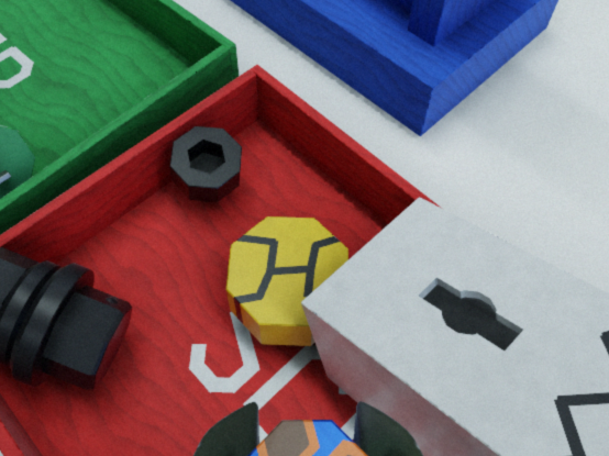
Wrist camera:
The straight-line distance between the gripper tips and the grommet @ column 212, row 157 is 15.7 centimeters.
Relative to the jaws, the side-to-side position of the black faceted cylinder @ column 74, row 331 is 6.5 centimeters left.
The forward distance from the fingertips along the tool axis to the black faceted cylinder @ column 74, row 331 is 7.6 centimeters.
